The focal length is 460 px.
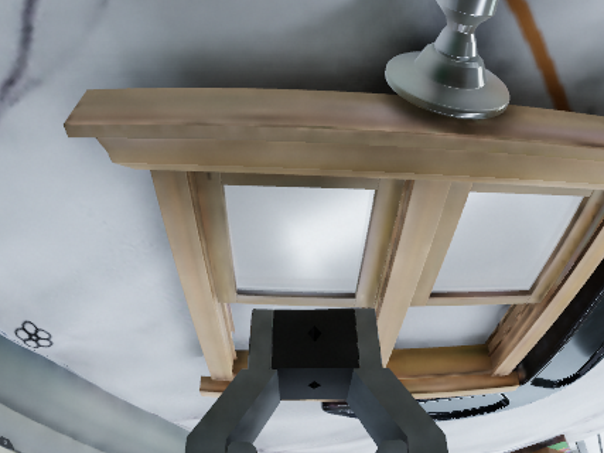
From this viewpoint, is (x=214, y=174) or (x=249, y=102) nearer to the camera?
(x=249, y=102)

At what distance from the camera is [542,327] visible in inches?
6.35

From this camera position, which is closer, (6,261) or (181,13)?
(181,13)

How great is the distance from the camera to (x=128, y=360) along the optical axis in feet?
0.679

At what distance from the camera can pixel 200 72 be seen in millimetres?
106

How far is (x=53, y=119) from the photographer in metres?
0.114

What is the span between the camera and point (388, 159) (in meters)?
0.096

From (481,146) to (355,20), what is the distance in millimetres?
40

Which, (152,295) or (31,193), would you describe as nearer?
(31,193)

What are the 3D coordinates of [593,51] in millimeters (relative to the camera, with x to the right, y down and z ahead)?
(76, -44, 98)

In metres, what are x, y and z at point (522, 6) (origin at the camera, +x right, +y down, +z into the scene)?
(0.051, -0.050, 0.090)

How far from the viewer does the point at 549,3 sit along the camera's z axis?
0.292ft

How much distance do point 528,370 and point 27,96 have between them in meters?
0.222

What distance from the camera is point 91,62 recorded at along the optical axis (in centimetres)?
10.3

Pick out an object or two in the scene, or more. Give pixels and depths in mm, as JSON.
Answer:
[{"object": "wooden window", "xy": [406, 176], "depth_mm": 103}]

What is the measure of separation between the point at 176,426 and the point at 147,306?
0.149 metres

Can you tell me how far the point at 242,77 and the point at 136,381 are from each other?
0.577 ft

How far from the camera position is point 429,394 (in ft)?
0.622
